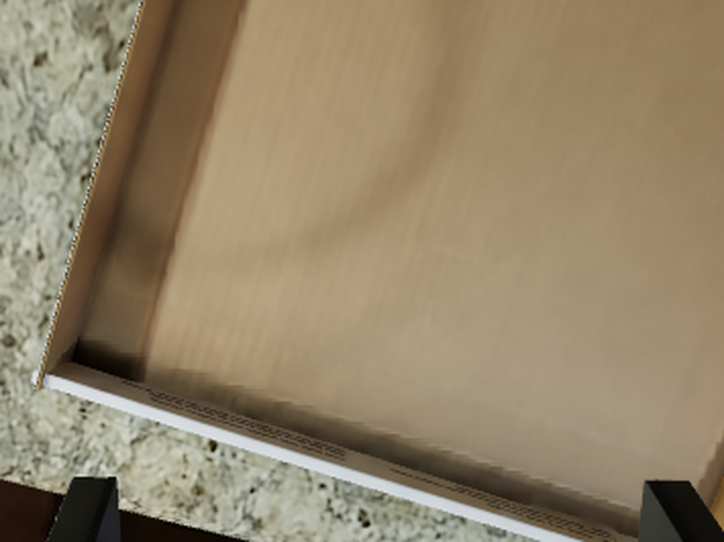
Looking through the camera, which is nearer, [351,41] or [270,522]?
[351,41]

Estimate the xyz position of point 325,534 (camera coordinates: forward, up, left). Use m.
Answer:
(0.537, -0.129, 0.018)

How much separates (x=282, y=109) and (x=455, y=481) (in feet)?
0.645

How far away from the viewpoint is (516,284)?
0.519m

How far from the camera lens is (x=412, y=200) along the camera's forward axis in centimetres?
51.2

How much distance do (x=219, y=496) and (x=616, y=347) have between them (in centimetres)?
20.4

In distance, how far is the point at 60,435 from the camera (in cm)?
52.6

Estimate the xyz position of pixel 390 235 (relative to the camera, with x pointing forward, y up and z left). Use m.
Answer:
(0.514, 0.017, -0.013)

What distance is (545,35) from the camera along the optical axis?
0.503 meters

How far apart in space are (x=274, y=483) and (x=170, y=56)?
0.210 meters

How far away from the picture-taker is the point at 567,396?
528mm

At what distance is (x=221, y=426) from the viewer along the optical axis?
0.493 metres

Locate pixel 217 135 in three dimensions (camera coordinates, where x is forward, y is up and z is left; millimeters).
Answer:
(506, 63, 67)

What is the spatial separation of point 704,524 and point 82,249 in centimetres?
36.3

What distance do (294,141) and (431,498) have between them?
0.572 ft

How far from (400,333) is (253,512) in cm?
11.4

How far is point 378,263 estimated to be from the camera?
516 millimetres

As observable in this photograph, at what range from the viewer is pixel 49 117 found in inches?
19.85

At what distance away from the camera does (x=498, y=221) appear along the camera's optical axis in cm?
51.5
